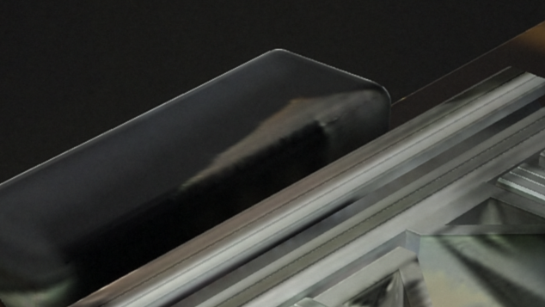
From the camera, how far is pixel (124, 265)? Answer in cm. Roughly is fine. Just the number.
72
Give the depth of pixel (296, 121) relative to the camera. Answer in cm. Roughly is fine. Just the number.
78
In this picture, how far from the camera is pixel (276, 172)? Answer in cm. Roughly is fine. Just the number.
77
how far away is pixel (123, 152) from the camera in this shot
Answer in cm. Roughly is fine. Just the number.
76
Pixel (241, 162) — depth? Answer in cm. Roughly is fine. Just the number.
76
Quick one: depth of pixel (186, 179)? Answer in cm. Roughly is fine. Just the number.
75
